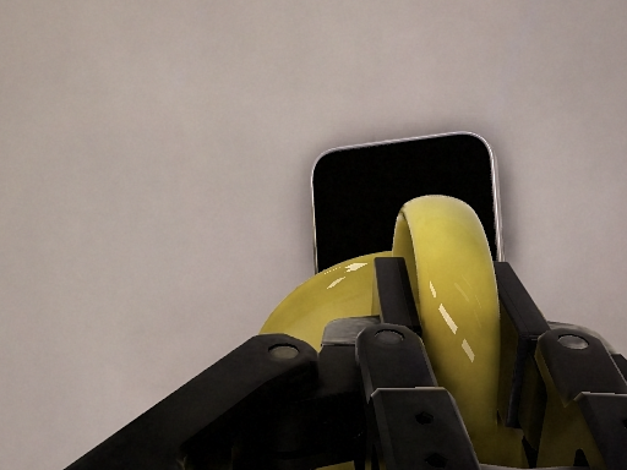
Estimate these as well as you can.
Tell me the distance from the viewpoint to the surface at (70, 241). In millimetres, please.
344 mm.
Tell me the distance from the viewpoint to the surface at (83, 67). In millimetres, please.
347 mm.
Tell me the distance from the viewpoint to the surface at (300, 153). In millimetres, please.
304 mm.
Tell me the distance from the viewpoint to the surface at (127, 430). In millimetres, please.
100 mm.
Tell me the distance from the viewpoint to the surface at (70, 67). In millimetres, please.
350 mm.
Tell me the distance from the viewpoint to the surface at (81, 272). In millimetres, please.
340 mm.
